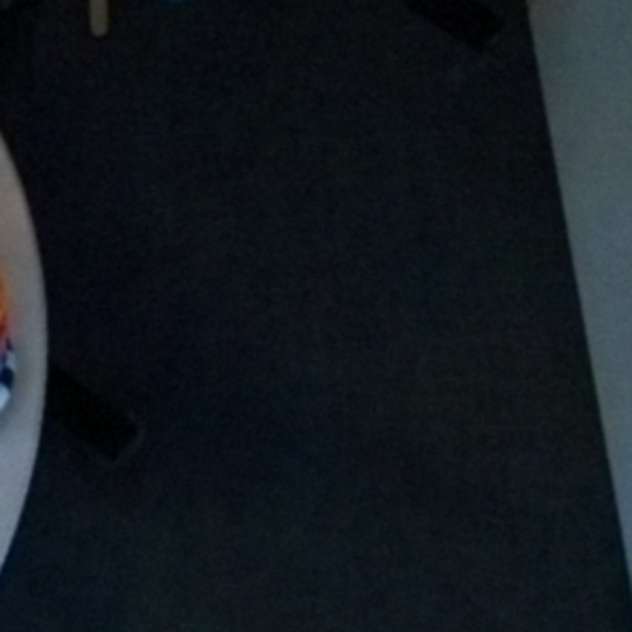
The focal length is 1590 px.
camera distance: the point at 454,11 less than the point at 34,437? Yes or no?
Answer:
No
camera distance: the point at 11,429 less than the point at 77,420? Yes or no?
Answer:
Yes
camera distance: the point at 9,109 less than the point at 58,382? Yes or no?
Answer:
Yes
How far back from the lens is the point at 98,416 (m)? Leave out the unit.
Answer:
2.04
